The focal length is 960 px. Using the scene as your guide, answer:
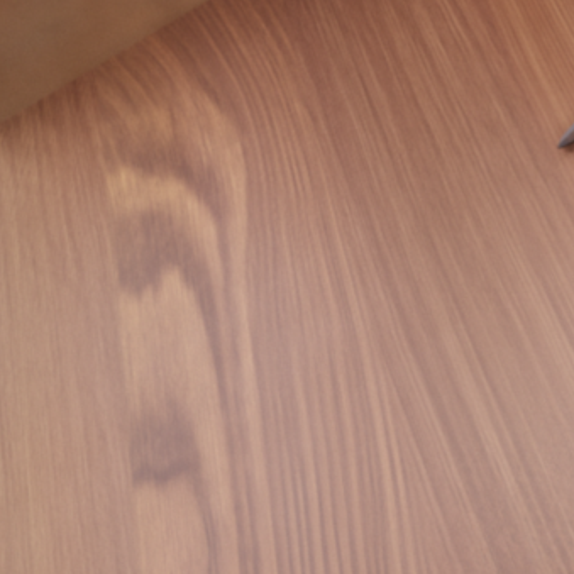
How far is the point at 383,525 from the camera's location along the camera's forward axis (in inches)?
17.34

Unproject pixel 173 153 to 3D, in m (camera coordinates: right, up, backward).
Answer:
(-0.073, 0.086, -0.614)

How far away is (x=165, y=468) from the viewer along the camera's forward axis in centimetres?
51.3

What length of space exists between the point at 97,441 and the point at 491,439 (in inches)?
8.92

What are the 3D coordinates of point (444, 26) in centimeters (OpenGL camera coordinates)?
(9.2, 15.3, -54.9)

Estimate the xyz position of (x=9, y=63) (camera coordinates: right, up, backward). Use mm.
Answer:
(-196, 158, -676)

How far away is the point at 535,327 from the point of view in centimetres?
44.4

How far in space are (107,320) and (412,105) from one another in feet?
0.723

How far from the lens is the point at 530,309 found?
1.473 feet

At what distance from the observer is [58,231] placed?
635mm

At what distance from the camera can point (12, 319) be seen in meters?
0.620

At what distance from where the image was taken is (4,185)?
2.247ft

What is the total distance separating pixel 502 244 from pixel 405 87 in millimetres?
125

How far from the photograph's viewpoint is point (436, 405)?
0.452 m

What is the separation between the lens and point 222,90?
61.7 cm
